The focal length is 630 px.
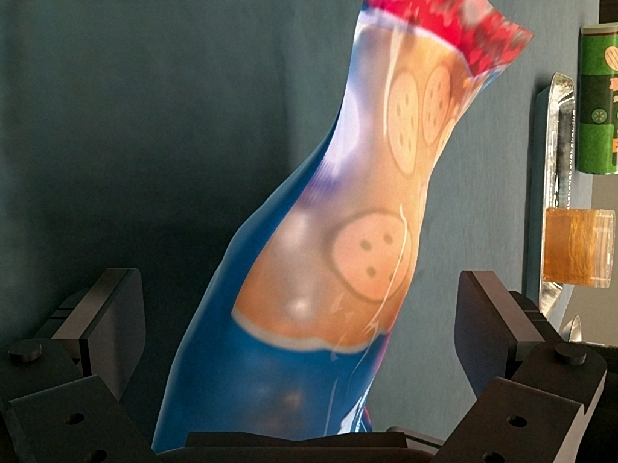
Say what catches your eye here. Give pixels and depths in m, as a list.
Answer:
- rectangular metal tray [559, 160]: 0.746 m

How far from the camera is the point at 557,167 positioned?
74.7 cm

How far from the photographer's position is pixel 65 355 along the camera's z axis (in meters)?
0.106

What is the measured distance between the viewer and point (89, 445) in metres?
0.077

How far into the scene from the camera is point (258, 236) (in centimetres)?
12.2

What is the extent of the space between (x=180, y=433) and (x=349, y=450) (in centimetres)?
5.7

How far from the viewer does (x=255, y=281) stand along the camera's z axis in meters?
0.121

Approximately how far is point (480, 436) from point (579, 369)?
0.034 meters

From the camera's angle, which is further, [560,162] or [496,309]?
[560,162]

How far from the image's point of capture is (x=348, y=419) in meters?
0.148

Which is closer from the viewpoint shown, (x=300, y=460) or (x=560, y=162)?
(x=300, y=460)

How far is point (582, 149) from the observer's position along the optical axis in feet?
2.968

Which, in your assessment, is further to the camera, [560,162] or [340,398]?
[560,162]

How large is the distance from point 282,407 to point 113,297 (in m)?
0.042

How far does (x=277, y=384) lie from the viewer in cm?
12.9

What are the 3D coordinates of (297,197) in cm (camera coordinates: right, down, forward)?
(-0.2, -0.6, 11.7)

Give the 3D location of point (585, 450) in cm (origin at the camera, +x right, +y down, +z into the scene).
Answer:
(4.6, 3.7, 10.5)

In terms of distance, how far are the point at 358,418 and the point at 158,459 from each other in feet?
0.353
